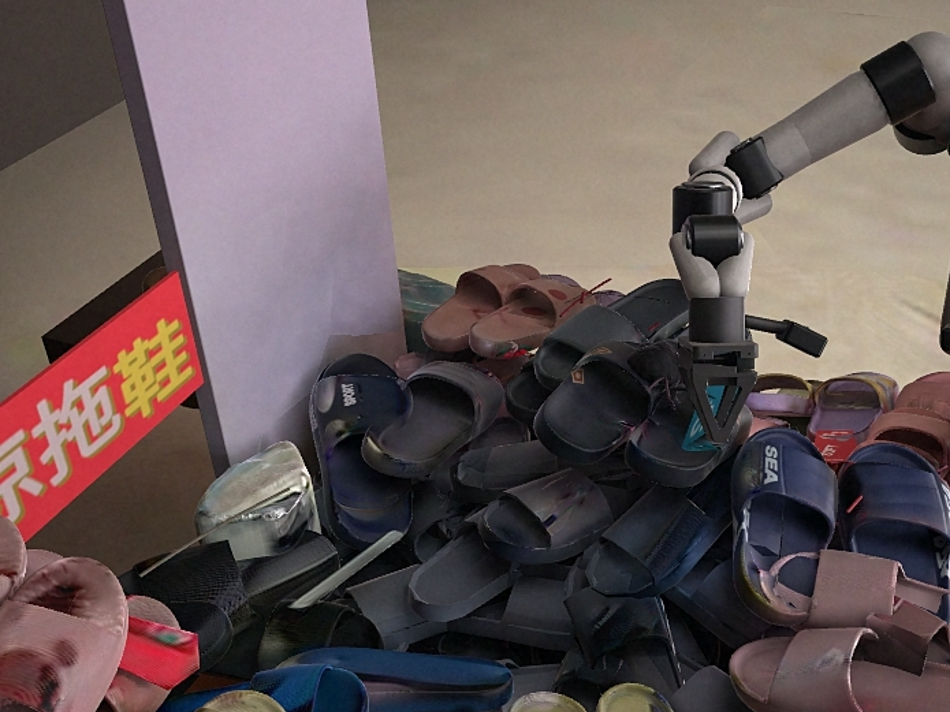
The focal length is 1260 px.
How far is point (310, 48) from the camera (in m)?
1.493
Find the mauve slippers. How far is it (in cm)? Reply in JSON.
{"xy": [860, 694], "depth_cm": 118.5}
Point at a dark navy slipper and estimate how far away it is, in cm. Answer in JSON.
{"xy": [356, 416], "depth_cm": 155.4}
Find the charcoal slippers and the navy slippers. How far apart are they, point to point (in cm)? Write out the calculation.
Charcoal slippers: pixel (681, 455), depth ≈ 136.4 cm
Navy slippers: pixel (875, 503), depth ≈ 132.0 cm
Offset across the image ≈ 20.3 cm
Depth offset = 136.4 − 132.0 = 4.4 cm
Total distance = √(offset across the image² + depth offset²) = √(20.3² + 4.4²) = 20.8 cm
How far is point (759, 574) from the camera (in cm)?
127.1
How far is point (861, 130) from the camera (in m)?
1.576
